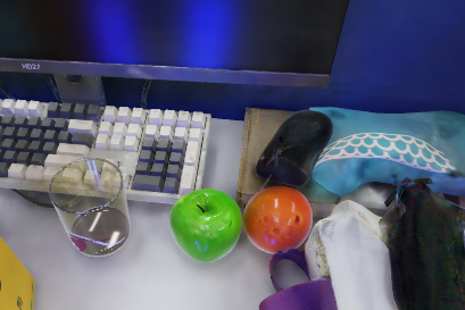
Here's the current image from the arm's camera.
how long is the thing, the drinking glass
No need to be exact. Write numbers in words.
Four inches
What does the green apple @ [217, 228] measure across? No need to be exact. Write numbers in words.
Three inches
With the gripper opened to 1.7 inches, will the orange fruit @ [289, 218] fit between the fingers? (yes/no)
No
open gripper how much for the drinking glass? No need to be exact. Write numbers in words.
Three inches
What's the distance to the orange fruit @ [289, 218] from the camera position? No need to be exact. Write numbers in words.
Eighteen inches
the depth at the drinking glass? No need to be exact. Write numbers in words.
Nineteen inches
